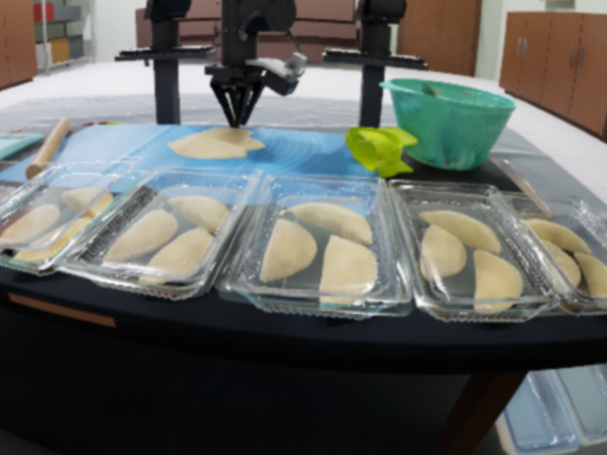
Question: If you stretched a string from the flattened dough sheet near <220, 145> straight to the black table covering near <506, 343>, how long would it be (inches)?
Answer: About 17.4 inches.

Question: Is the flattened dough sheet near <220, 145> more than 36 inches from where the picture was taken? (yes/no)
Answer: no

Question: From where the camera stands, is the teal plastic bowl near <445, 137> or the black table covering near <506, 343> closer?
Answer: Going with the black table covering.

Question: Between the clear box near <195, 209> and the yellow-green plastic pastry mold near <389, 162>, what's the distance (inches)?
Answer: They're about 9.5 inches apart.

